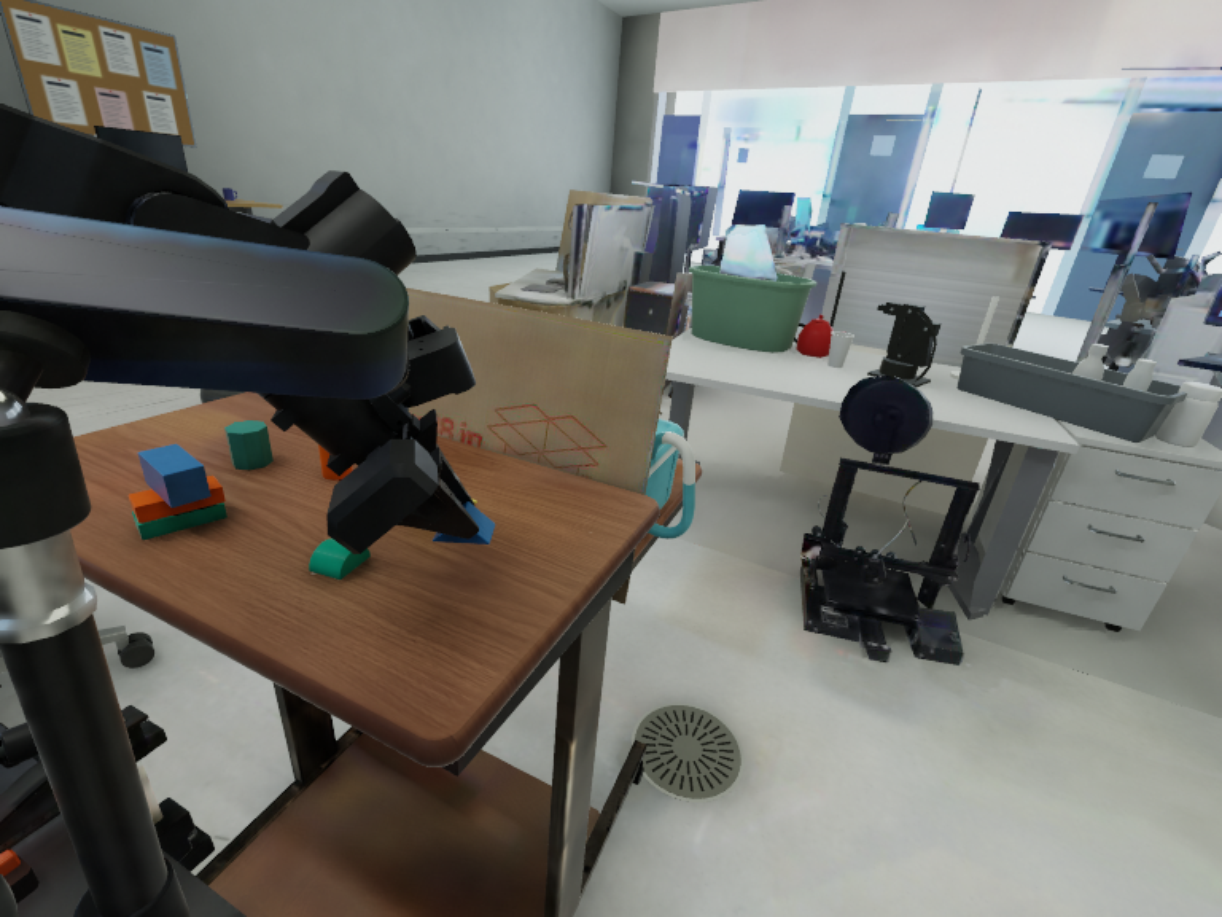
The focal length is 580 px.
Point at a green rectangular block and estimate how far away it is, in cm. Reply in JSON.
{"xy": [201, 515], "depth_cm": 48.9}
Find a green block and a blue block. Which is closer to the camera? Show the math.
Green block: pixel (244, 448), depth ≈ 57.6 cm
Blue block: pixel (180, 472), depth ≈ 45.3 cm
Compare the depths: 45.3 < 57.6
Closer: blue block
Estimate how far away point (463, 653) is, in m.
0.383
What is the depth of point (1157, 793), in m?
1.200
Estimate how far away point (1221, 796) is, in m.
1.205
